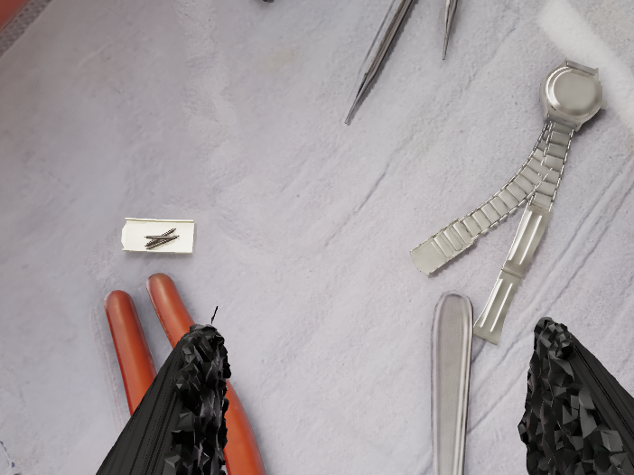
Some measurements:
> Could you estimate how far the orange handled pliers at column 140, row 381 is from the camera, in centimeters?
31.9 centimeters.
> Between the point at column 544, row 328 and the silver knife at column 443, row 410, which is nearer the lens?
The point at column 544, row 328.
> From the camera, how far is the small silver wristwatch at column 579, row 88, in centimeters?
35.2 centimeters.
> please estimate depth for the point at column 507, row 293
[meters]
0.338 meters.
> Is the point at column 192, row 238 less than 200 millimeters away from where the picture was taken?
No.
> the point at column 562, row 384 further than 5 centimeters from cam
Yes.
